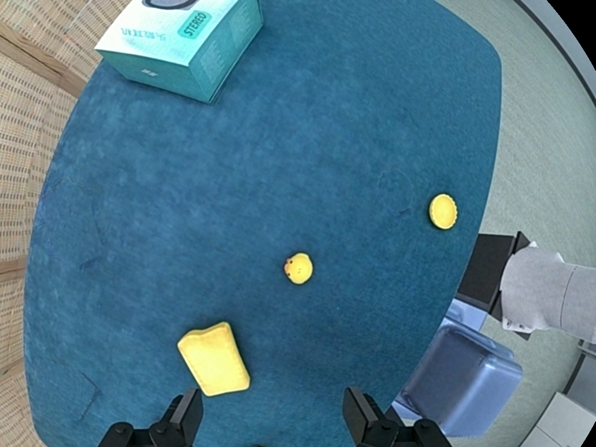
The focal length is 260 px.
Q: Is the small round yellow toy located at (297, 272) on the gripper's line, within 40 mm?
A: No.
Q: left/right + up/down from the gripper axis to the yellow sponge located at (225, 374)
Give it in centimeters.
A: The gripper should go 6.1 cm to the left and 8.2 cm down.
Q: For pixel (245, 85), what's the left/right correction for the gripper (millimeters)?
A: From here, 35 mm to the left.
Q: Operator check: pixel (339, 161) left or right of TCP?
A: I'm going with right.
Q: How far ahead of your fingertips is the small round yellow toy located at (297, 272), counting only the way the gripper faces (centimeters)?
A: 16.1 cm from the fingertips.
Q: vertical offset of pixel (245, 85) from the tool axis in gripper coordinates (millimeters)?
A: The gripper's vertical error to pixel (245, 85), expressed in its own frame, is 314 mm up.
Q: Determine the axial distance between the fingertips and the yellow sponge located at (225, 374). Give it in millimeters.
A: Roughly 175 mm ahead of the tips.
